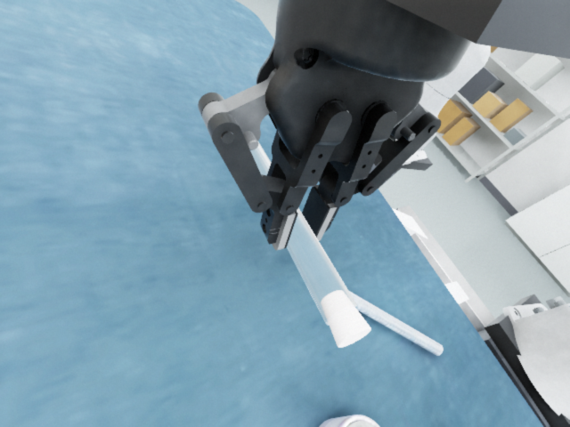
Which has the larger depth value, the spot at pixel (93,307) or the spot at pixel (351,323)? Answer: The spot at pixel (93,307) is further.
how far away is the clear test tube near (331,286) from the spot at pixel (311,54)
Report lengths in millimetres. Answer: About 118mm apart.
Is the thin grey tube near (410,332) less than 180mm away from where the picture was taken? Answer: No
Which is closest to the camera between the white stopper near (347,323) and the spot at pixel (311,54)? Answer: Should be the spot at pixel (311,54).
Okay, the clear test tube near (331,286) versus the spot at pixel (352,18): which one's closer to the camera? Answer: The closer one is the spot at pixel (352,18).
Estimate the camera's range to the spot at pixel (223,22). Report lengths in millimetres. Answer: I'd say 617mm.
